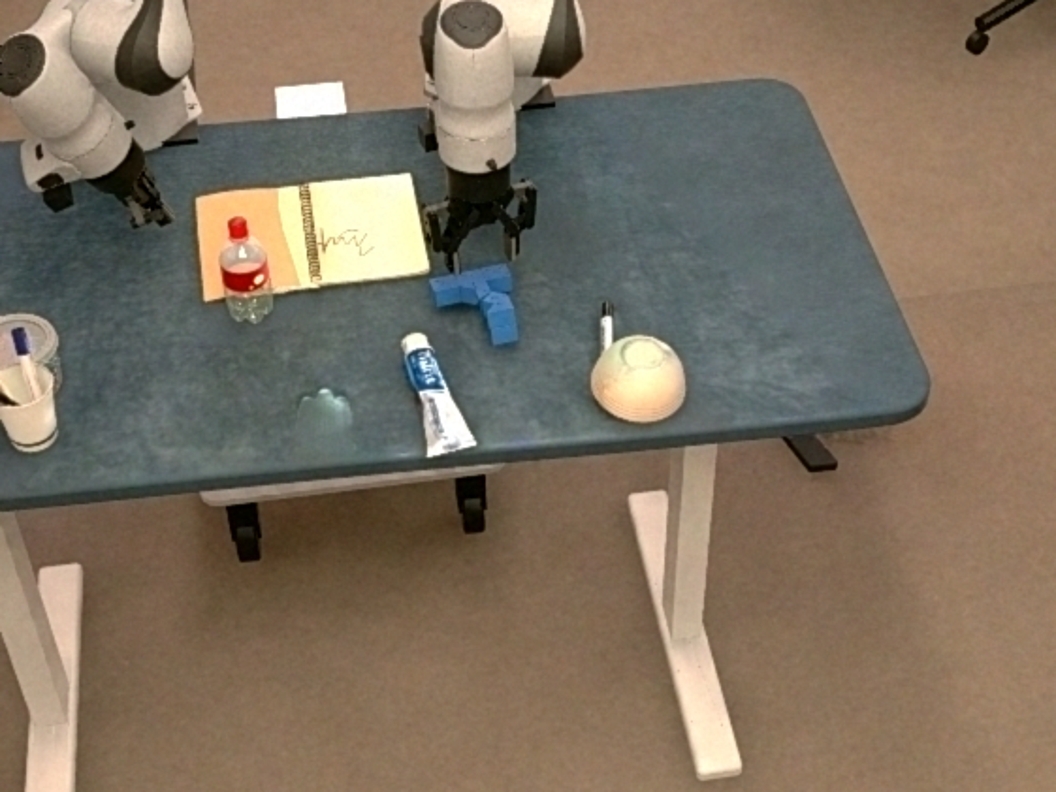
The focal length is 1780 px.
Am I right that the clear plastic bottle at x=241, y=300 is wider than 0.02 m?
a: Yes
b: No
a
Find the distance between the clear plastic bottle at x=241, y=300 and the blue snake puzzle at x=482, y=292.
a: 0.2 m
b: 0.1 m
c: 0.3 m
c
